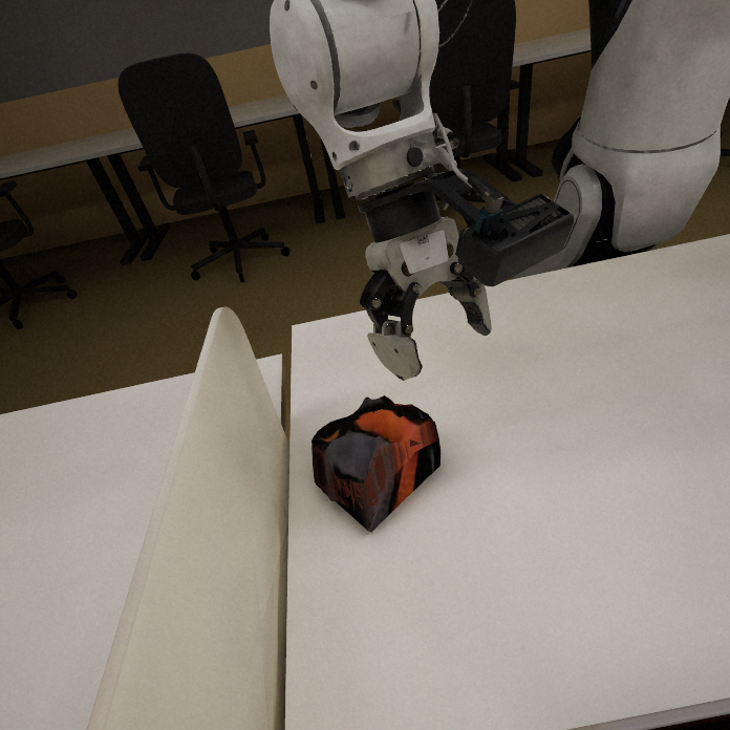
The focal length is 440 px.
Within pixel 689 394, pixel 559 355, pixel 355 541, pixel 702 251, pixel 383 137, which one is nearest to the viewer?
pixel 383 137

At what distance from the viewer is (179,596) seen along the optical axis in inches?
9.64

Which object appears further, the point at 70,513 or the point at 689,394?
the point at 70,513

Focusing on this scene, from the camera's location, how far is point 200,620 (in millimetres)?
263

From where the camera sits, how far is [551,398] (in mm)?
553

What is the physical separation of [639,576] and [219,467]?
37.1 cm

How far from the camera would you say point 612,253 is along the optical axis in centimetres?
114.5

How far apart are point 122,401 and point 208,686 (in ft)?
2.152

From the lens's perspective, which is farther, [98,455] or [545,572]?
[98,455]

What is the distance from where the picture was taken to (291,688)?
0.354 meters

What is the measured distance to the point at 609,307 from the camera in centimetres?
67.5

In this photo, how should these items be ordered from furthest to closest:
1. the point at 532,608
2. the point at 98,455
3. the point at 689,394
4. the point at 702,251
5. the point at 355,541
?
the point at 702,251, the point at 98,455, the point at 689,394, the point at 355,541, the point at 532,608

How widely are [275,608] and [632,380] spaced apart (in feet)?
1.627

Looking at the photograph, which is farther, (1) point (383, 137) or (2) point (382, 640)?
(2) point (382, 640)

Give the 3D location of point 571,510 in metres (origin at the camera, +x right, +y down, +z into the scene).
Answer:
(0.206, 0.146, 0.434)

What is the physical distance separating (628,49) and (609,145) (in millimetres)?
142

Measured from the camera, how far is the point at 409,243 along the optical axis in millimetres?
347

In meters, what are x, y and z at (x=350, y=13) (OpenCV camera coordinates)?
(-0.009, -0.216, 0.278)

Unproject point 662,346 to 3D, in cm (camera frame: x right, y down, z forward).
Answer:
(40.1, -2.4, 59.1)

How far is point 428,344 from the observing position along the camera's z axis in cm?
68.0

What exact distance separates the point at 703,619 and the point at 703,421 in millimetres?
229

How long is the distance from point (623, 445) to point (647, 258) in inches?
17.33

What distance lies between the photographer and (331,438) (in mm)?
480
